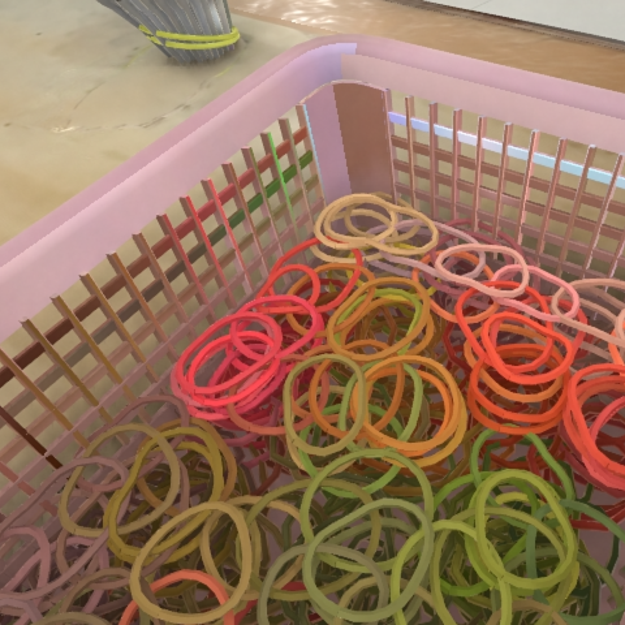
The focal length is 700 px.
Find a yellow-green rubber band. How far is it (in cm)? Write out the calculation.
Pixel: (509, 474)
Edges: (490, 479), (552, 585)
Size in the image = √((552 - 490)² + (585 - 479)²) = 123 px
Real size ≈ 2.5 cm
Depth = focal length × real size / size in the image = 700 × 2.5 / 123 = 14.2 cm
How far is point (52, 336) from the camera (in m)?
0.154
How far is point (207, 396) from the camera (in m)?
0.178
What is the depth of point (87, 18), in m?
0.377
